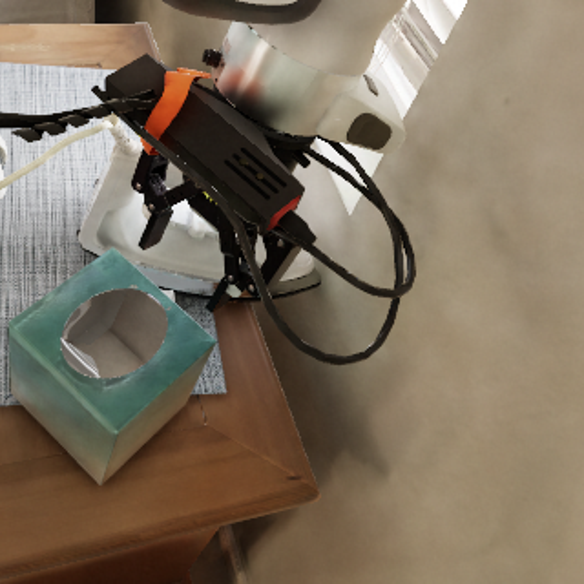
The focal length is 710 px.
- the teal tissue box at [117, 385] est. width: 6.2 inches.
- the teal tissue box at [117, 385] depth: 20.0 inches.
